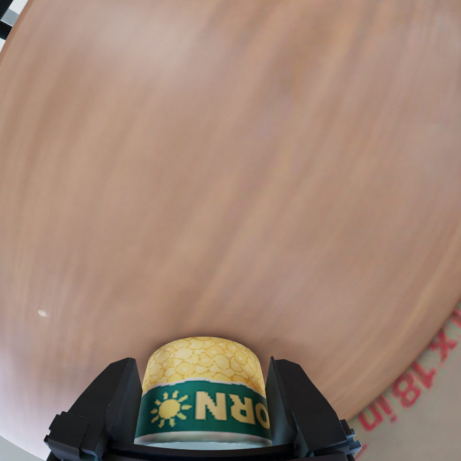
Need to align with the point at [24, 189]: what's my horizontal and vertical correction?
Left by 3.3 inches, up by 3.1 inches.
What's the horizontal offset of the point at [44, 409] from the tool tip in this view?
Left by 5.8 inches.
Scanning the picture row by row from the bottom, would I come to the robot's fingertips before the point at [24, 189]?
Yes.
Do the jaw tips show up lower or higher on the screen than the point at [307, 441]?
Higher.
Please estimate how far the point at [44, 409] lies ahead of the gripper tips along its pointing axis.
Approx. 1.5 inches.
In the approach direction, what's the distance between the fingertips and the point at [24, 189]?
Approx. 0.9 inches.
